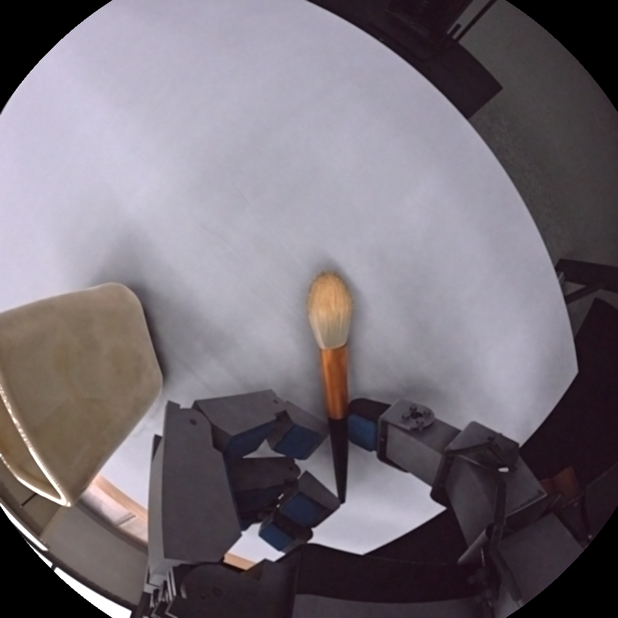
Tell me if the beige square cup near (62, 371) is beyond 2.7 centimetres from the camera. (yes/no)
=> Yes.
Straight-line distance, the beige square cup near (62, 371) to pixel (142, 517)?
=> Approximately 36.3 centimetres.
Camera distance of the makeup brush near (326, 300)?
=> Approximately 11.2 centimetres.
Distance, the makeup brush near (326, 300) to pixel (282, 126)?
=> Approximately 10.6 centimetres.
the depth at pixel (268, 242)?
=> Approximately 13.6 centimetres.
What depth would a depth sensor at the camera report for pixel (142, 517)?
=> Approximately 22.4 centimetres.
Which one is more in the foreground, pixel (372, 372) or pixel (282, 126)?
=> Pixel (282, 126).
